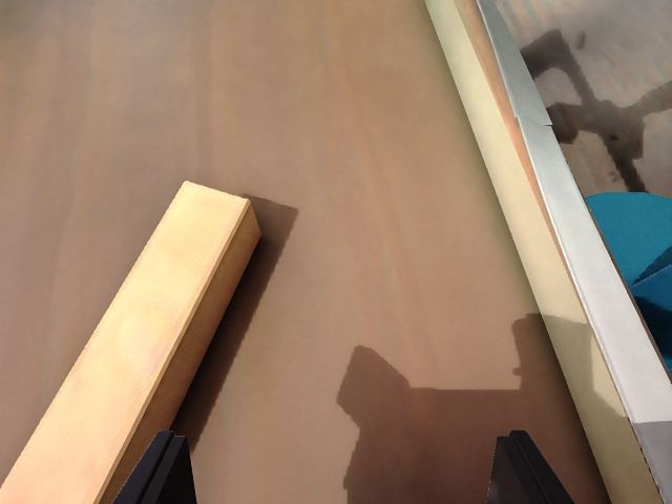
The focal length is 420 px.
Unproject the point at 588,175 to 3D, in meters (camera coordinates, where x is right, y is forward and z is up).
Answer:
(0.733, 1.223, 0.221)

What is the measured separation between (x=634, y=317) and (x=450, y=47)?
0.189m

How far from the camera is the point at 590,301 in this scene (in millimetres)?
165

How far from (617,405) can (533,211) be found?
0.284 feet

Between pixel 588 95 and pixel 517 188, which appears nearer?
pixel 517 188

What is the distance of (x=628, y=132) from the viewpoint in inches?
50.90

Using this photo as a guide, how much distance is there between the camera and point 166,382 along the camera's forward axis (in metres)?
0.162

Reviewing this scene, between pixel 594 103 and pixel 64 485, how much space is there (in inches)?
63.37

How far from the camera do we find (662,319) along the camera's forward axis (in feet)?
2.165

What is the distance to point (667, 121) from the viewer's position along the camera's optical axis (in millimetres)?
1314

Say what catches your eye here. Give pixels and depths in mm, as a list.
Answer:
- edge banding strip (654, 431): 147 mm
- light brown wooden block (167, 339): 162 mm

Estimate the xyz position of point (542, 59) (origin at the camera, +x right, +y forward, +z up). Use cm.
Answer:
(69.9, 142.9, 65.3)

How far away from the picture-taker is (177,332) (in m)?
0.163

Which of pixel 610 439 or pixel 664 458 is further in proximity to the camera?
pixel 610 439

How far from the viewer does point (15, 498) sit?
5.48 inches

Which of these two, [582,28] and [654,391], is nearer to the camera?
[654,391]

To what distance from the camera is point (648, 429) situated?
147mm

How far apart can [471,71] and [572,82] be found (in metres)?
1.414
